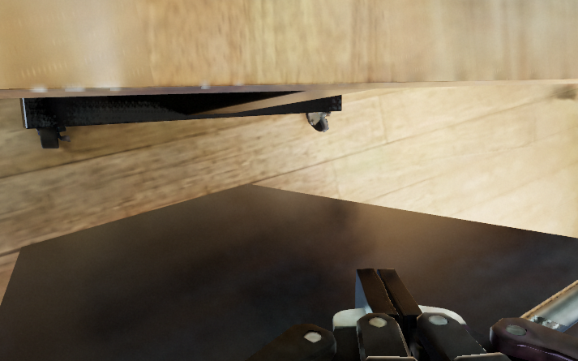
Operator: I'd like to know the distance between the surface at (289, 345) and the surface at (437, 132).
Robot: 1278 millimetres
Operator: How far does the surface at (254, 264) lie from the point of view of this shot?
Robot: 419 millimetres
Operator: What's the depth of the surface at (289, 345) in this frame?
Robot: 109 millimetres
Operator: Compared with the surface at (50, 298), is the surface at (497, 161) farther from the camera?
Robot: yes
Operator: Next: the surface at (388, 218) or the surface at (408, 134), which is closer to the camera?
Robot: the surface at (388, 218)
Operator: What's the camera's distance to the surface at (437, 132)?
Robot: 1294 millimetres
